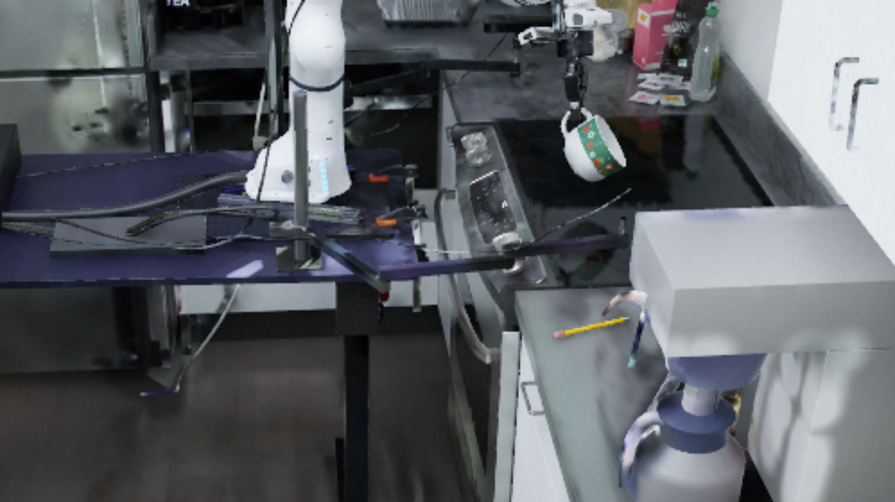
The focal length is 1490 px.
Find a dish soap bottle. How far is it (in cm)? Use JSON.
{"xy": [709, 47], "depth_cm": 351.8}
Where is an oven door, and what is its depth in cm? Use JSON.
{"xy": [470, 334], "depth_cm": 299.0}
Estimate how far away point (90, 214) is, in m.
3.13
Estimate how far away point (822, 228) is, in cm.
204.0
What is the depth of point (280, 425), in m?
4.09
